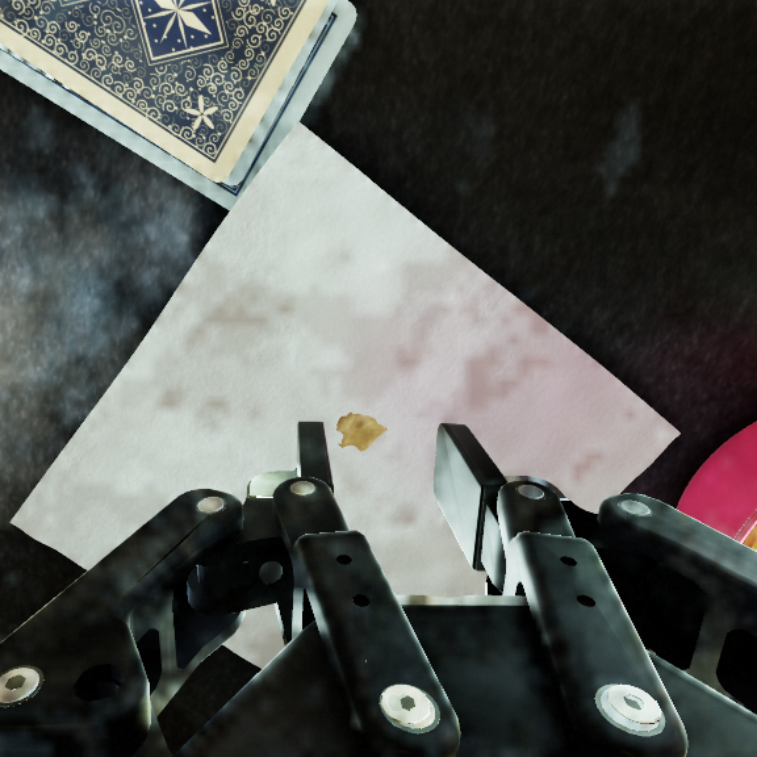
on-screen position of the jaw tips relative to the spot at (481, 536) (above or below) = above
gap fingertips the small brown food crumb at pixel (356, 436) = 0.033 metres
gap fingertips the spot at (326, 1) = 0.120 metres
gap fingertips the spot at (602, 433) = 0.088 metres
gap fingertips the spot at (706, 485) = 0.114 metres
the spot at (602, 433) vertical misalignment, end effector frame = 0.010 metres down
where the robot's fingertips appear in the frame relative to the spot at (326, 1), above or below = below
